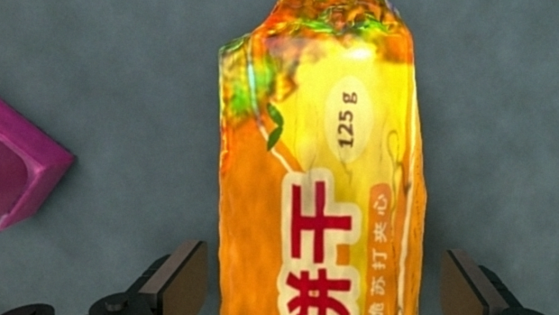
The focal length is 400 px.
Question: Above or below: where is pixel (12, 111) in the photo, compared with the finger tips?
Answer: above

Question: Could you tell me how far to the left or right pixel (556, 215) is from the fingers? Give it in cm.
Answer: right 9.2 cm

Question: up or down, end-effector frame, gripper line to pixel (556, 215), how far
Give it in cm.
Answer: up 1.2 cm

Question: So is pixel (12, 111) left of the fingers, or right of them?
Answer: left

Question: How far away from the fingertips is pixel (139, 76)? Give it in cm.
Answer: 10.2 cm

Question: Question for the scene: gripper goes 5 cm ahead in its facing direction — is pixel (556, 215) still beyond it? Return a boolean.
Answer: false

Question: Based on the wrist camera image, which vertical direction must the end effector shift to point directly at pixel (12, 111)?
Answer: up

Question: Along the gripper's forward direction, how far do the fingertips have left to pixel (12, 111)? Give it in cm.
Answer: 1.6 cm

